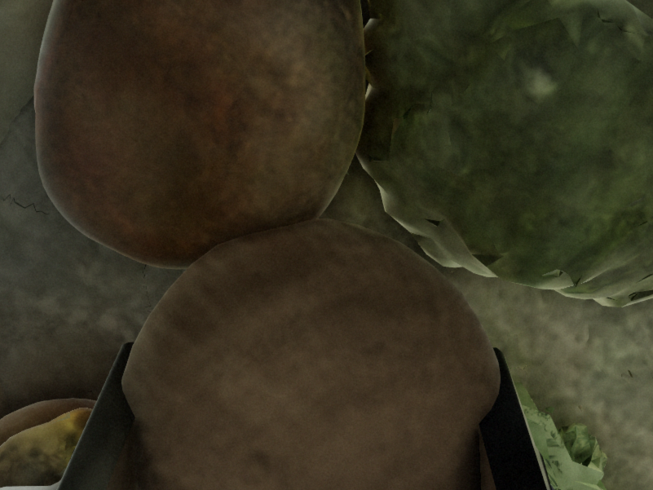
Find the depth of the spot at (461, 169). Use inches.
roughly 4.2 inches

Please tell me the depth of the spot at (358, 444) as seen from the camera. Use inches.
roughly 3.7 inches

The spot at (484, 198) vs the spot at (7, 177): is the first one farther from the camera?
nope

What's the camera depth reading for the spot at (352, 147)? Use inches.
roughly 4.4 inches

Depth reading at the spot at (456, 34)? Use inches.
roughly 4.0 inches

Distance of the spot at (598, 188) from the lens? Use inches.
roughly 4.1 inches

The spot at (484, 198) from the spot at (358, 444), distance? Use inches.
roughly 1.5 inches

